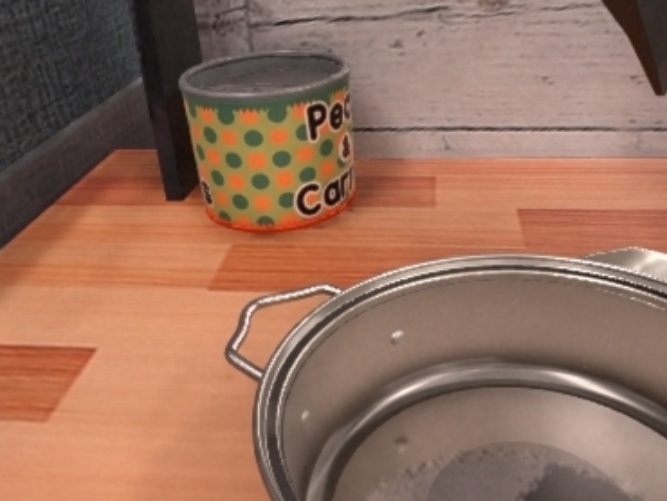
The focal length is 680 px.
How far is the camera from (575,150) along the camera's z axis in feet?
1.015

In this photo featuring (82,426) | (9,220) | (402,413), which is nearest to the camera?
(402,413)

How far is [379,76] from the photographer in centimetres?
30.8

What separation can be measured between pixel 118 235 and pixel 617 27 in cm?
22.7

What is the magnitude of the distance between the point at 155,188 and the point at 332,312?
0.192 m

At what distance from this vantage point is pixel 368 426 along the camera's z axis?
0.162 meters

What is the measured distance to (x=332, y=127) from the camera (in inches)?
10.19

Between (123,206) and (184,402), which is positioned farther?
(123,206)

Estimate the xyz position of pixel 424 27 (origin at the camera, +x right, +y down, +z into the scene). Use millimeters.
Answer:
(41, -99, 293)

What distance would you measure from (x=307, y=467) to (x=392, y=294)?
4.2 cm

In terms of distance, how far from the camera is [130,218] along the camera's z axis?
11.56 inches

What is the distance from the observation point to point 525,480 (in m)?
0.145

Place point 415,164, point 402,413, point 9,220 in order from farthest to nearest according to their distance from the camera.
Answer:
point 415,164
point 9,220
point 402,413

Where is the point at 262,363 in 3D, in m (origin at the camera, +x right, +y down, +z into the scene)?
(-0.020, 0.032, 0.202)

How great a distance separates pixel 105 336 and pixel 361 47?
0.167 m

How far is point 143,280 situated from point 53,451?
0.079 metres

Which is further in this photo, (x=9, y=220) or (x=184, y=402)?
(x=9, y=220)

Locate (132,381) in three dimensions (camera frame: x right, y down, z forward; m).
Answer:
(-0.057, 0.036, 0.201)

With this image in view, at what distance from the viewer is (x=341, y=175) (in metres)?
0.273

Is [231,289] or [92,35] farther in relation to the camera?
[92,35]

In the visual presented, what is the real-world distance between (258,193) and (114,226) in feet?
0.229

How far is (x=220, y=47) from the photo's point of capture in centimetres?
31.5

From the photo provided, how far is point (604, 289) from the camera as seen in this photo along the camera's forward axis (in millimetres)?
158
